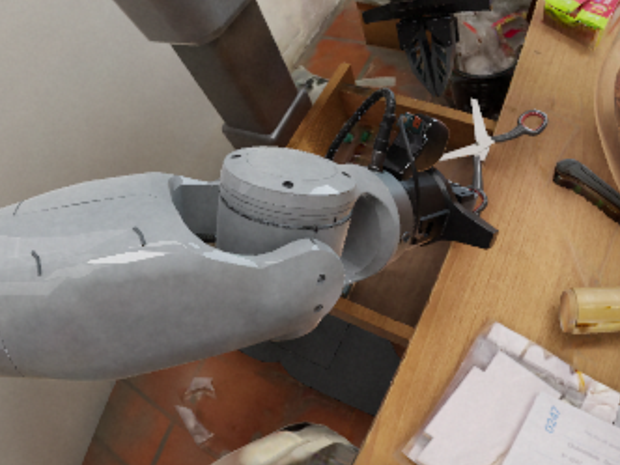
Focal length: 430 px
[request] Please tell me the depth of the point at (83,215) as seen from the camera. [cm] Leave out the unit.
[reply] 18.0
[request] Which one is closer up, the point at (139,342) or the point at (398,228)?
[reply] point at (139,342)
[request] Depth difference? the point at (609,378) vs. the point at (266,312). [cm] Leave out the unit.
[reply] 12.8
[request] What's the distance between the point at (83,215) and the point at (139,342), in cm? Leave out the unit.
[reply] 6.3
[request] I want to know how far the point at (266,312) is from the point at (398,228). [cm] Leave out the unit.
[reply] 11.4
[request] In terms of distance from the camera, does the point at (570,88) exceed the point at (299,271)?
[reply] Yes.
